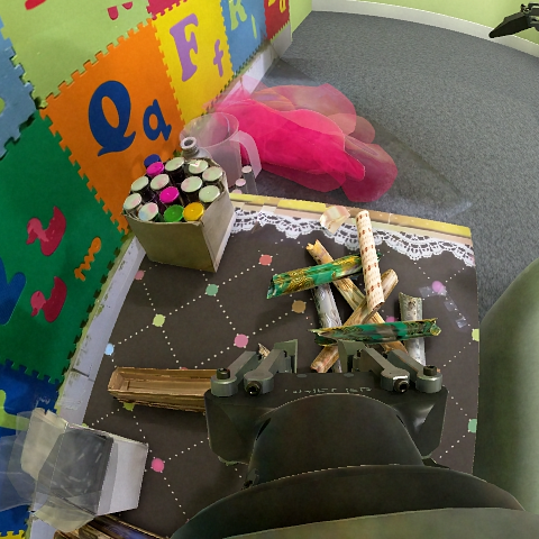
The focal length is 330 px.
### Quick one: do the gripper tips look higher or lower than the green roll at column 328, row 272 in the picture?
lower

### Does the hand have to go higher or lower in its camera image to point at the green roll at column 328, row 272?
up

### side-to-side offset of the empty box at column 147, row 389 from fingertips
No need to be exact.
15 cm to the left

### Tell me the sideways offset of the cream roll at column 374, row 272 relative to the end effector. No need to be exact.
6 cm to the right

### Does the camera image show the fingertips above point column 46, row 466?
yes

